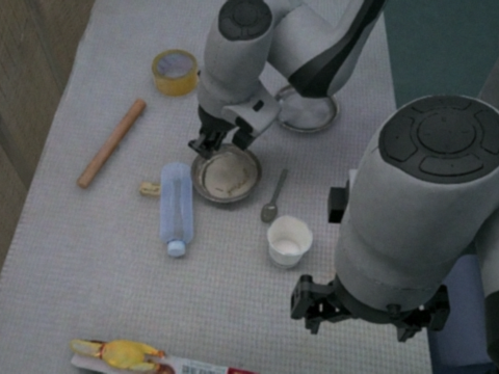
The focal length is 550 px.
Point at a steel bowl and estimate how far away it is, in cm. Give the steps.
Pixel: (254, 164)
Opposite edges: (195, 189), (257, 158)
Size in pixels = √((257 − 195)² + (189 − 158)²) = 69 px
Real size ≈ 13.5 cm
Distance = focal length × real size / size in pixels = 550 × 13.5 / 69 = 107.6 cm
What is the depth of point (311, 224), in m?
1.010
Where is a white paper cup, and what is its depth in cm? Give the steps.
Pixel: (283, 238)
Opposite edges: (271, 259), (303, 220)
Size in pixels = √((303 − 271)² + (259 − 220)²) = 50 px
Real size ≈ 9.1 cm
Distance = focal length × real size / size in pixels = 550 × 9.1 / 50 = 100.1 cm
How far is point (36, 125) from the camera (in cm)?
160.4
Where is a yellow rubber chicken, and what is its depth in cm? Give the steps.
Pixel: (129, 355)
Opposite edges: (115, 368), (118, 339)
Size in pixels = √((118 − 115)² + (368 − 339)²) = 29 px
Real size ≈ 4.2 cm
Distance = focal length × real size / size in pixels = 550 × 4.2 / 29 = 79.7 cm
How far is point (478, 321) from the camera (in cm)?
104.3
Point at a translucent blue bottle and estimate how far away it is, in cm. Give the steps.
Pixel: (177, 230)
Opposite edges: (160, 203), (192, 203)
Size in pixels = 192 − 160 = 32 px
Real size ≈ 5.9 cm
Distance = focal length × real size / size in pixels = 550 × 5.9 / 32 = 101.4 cm
